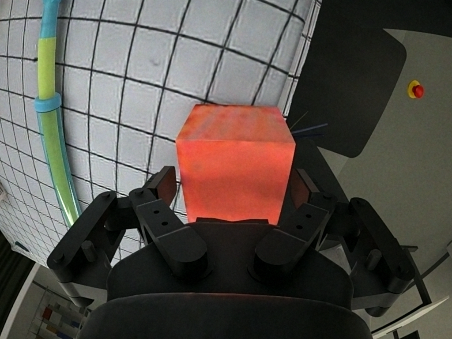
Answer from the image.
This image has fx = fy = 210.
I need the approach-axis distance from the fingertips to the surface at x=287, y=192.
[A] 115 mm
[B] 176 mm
[B]
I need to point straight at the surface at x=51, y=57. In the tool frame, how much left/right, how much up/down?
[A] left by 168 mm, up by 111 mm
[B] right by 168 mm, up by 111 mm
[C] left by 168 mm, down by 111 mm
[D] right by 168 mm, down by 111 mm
[A]
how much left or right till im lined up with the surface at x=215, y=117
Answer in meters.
left by 0.013 m
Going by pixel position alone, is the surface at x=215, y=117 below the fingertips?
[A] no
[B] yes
[A]
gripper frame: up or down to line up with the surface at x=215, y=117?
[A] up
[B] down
[A]
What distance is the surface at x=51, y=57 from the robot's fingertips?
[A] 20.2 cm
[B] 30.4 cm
[A]
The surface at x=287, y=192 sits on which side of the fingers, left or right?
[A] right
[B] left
[A]
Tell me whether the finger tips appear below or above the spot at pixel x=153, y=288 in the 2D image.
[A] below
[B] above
[B]
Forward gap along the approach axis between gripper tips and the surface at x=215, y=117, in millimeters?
10 mm
